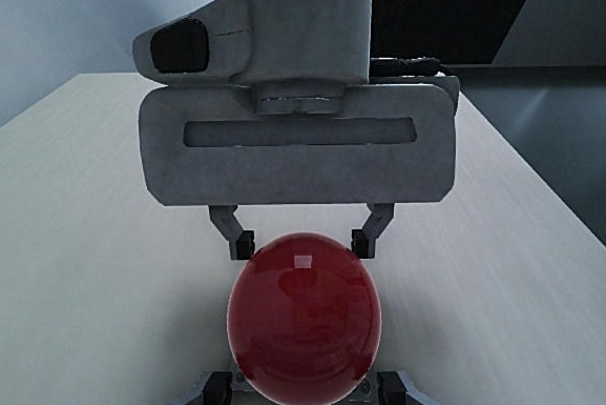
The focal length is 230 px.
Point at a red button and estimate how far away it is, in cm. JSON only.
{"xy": [307, 338], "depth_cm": 10.5}
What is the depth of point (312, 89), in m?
0.13
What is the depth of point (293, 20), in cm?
10.6
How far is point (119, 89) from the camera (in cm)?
40.9
